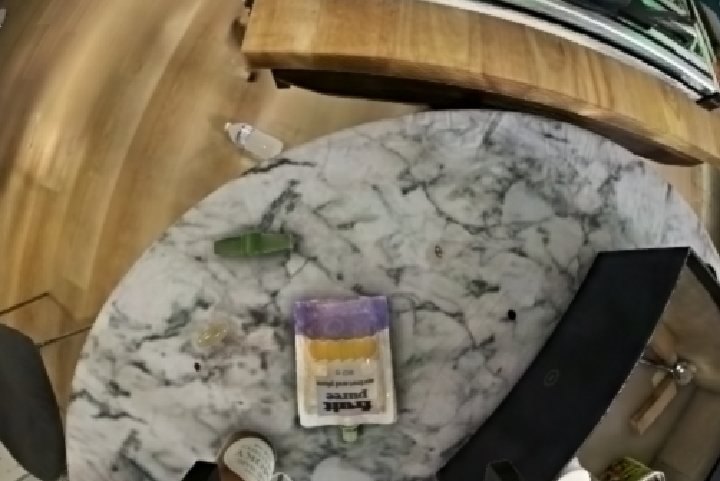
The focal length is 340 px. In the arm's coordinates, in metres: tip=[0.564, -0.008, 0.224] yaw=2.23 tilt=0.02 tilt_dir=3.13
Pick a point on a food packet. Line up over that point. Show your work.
Food packet: at (342, 378)
Spot straight below the gripper: (347, 361)
Error right in the image ≈ -0.003 m
Error up in the image ≈ -0.014 m
Image right, in the arm's axes = (cos(yaw), sin(yaw)) = (cos(2.23), sin(2.23)) = (-0.612, 0.790)
Image up, in the arm's axes = (-sin(yaw), cos(yaw)) = (-0.790, -0.612)
Move = error right * image right + error up * image up = -0.003 * (-0.612, 0.790) + (-0.014) * (-0.790, -0.612) = (0.013, 0.006) m
Goal = tip + move = (0.564, -0.008) + (0.013, 0.006) = (0.577, -0.002) m
Distance to move = sqrt(0.013^2 + 0.006^2) = 0.014 m
Already lined up (within 0.02 m)? 0.014 < 0.02, so yes
